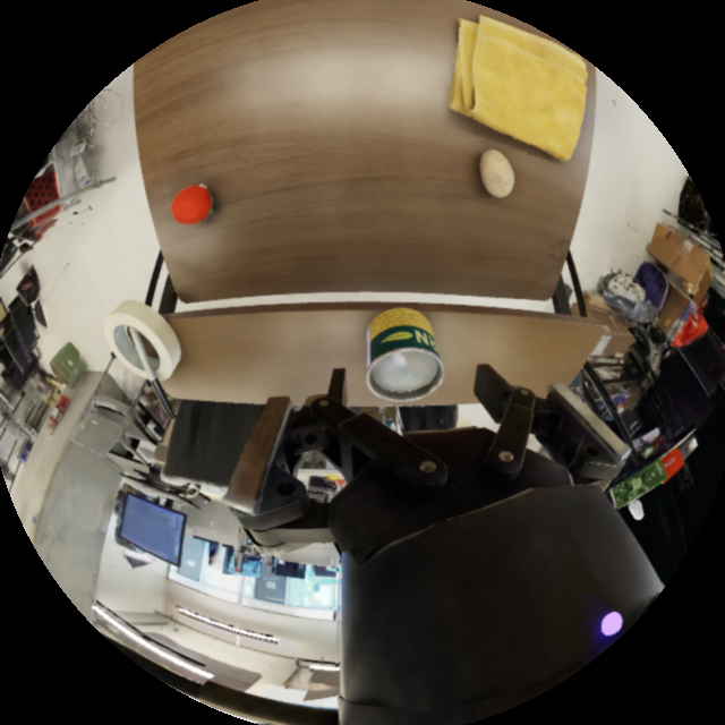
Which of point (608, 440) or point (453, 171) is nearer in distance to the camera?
point (608, 440)

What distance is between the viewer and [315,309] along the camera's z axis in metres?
0.232

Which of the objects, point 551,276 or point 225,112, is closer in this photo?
point 225,112

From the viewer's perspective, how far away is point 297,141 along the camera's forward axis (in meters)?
0.212

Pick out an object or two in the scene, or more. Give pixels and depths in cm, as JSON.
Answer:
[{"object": "corn can", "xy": [398, 342], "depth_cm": 19.5}, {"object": "cream masking tape roll", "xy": [152, 327], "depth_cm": 21.1}, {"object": "side chair", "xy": [109, 428], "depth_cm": 99.8}, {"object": "red tomato toy", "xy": [194, 202], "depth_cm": 21.6}, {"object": "yellow towel", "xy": [501, 109], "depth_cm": 15.5}]

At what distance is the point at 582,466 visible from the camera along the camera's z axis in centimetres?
6.5

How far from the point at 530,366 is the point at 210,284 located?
0.469 metres

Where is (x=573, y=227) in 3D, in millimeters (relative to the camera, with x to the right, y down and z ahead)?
(315, -202, 258)

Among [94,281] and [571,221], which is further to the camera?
[94,281]

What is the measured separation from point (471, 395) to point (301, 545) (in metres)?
0.301

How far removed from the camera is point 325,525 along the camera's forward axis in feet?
0.209

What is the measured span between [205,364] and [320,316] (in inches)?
6.57

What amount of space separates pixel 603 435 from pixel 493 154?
291mm

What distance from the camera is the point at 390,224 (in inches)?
11.42

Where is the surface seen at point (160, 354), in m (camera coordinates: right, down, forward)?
(-0.230, -0.010, 0.234)

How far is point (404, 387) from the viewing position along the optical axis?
232mm

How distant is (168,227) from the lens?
266 millimetres

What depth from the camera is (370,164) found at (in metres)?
0.237
